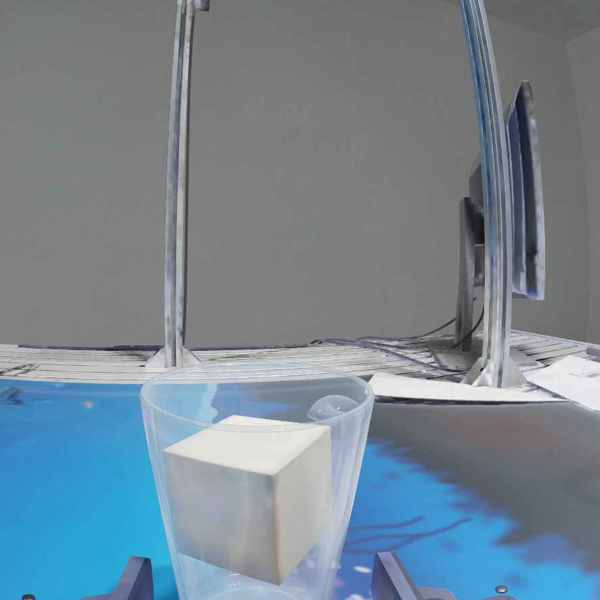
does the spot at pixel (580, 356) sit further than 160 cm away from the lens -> no
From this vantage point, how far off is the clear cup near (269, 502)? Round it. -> 13 cm
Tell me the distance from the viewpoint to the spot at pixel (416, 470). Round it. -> 36 cm
